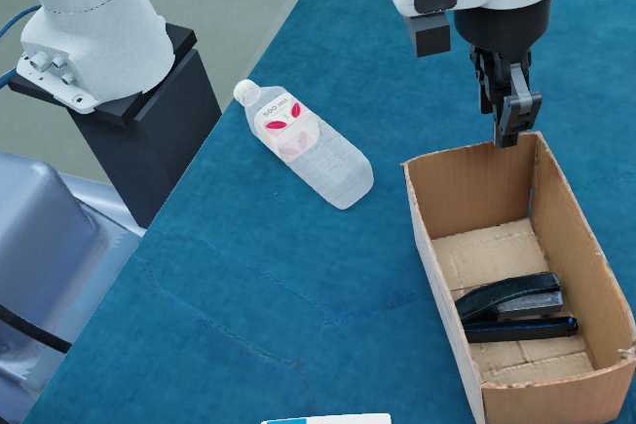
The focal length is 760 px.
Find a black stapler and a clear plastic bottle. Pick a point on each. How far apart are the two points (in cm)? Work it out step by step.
Black stapler: at (486, 326), depth ≈ 71.5 cm
Clear plastic bottle: at (269, 113), depth ≈ 88.9 cm
Gap in the image plane ≈ 30.3 cm
Depth gap = 88.9 - 71.5 = 17.4 cm
Total distance = √(gap in the image plane² + depth gap²) = √(30.3² + 17.4²) = 34.9 cm
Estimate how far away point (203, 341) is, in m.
0.775
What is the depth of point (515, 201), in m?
0.793
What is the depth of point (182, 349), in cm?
77.2
